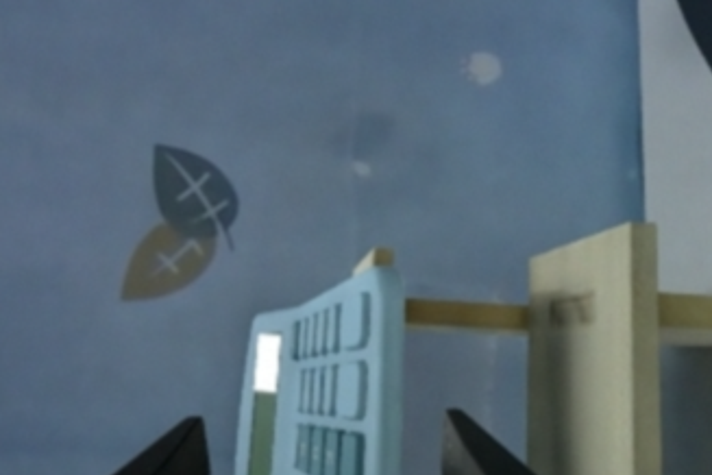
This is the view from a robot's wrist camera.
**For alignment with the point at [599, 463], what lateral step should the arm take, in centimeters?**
Right by 7.6 cm

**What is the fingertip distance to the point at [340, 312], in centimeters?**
About 10.4 cm

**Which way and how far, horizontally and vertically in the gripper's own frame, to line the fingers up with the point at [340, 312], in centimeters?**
Right by 0.3 cm, then down by 3.0 cm

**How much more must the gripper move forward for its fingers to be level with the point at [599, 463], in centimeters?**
About 4.2 cm

